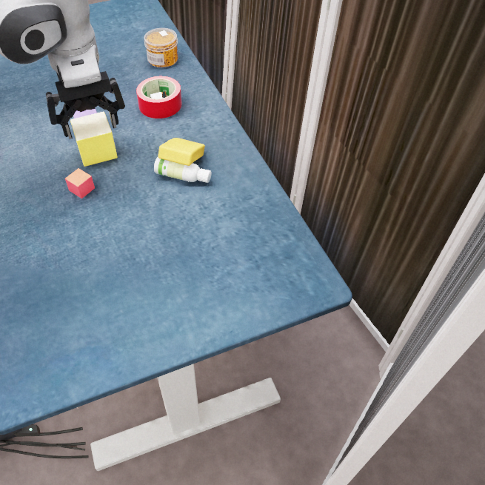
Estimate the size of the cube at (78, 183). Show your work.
True span ≈ 5.4 cm
Edges: (70, 191), (90, 174)
Span in pixels = √((90 − 70)² + (191 − 174)²) = 26 px
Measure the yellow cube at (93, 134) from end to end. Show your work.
True span ≈ 9.9 cm
Edges: (88, 115), (100, 162)
Span in pixels = √((100 − 88)² + (162 − 115)²) = 49 px
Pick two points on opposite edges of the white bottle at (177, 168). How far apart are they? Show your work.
True span ≈ 9.1 cm
Edges: (154, 164), (197, 173)
Span in pixels = √((197 − 154)² + (173 − 164)²) = 44 px
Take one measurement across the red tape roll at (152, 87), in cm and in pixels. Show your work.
True span ≈ 9.9 cm
Edges: (137, 99), (181, 94)
Span in pixels = √((181 − 137)² + (99 − 94)²) = 44 px
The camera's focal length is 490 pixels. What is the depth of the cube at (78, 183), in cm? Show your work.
Depth = focal length × true span / span in pixels = 490 × 5.4 / 26 = 101.8 cm
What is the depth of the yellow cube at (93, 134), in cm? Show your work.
Depth = focal length × true span / span in pixels = 490 × 9.9 / 49 = 99.0 cm
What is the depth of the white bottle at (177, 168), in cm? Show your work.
Depth = focal length × true span / span in pixels = 490 × 9.1 / 44 = 101.3 cm
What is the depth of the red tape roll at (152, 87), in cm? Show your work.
Depth = focal length × true span / span in pixels = 490 × 9.9 / 44 = 110.2 cm
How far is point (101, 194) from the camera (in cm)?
96.7
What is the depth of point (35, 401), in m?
0.708
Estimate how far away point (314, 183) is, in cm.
145.3
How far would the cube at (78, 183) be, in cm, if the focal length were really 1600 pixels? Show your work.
Depth = focal length × true span / span in pixels = 1600 × 5.4 / 26 = 332.3 cm
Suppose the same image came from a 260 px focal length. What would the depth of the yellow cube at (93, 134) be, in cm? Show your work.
Depth = focal length × true span / span in pixels = 260 × 9.9 / 49 = 52.5 cm
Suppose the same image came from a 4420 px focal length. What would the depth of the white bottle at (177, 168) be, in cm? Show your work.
Depth = focal length × true span / span in pixels = 4420 × 9.1 / 44 = 914.1 cm
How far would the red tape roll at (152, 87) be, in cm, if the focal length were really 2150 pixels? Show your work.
Depth = focal length × true span / span in pixels = 2150 × 9.9 / 44 = 483.8 cm
